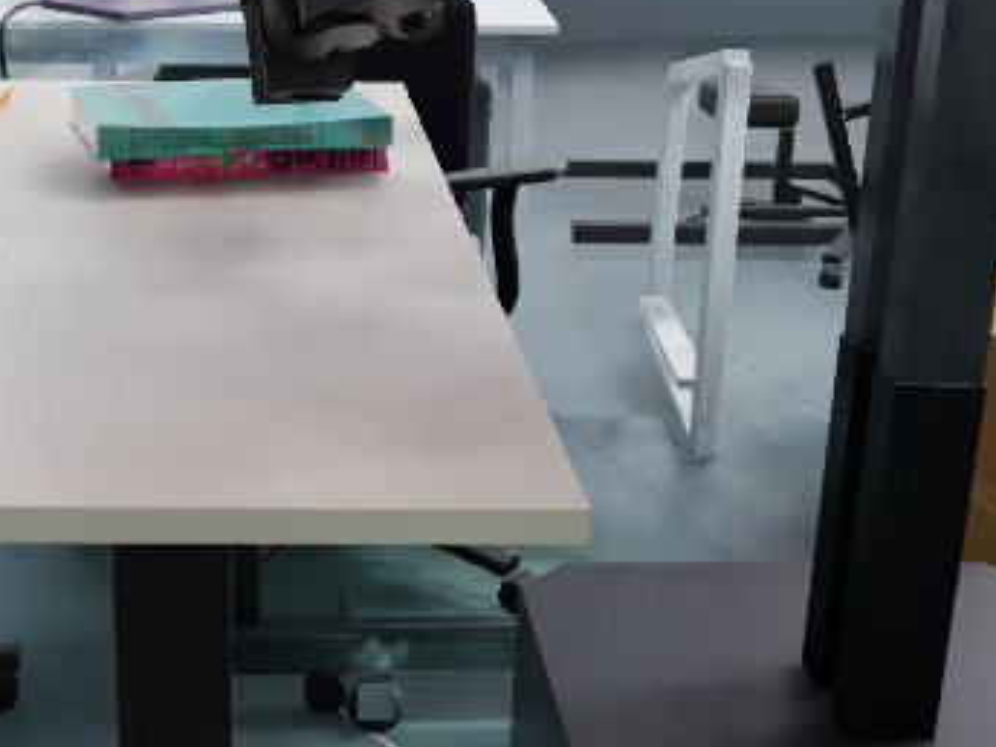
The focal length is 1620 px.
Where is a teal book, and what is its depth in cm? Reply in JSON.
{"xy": [183, 114], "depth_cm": 133.1}
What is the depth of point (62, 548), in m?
2.41
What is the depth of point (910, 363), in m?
1.39
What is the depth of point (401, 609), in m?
2.24
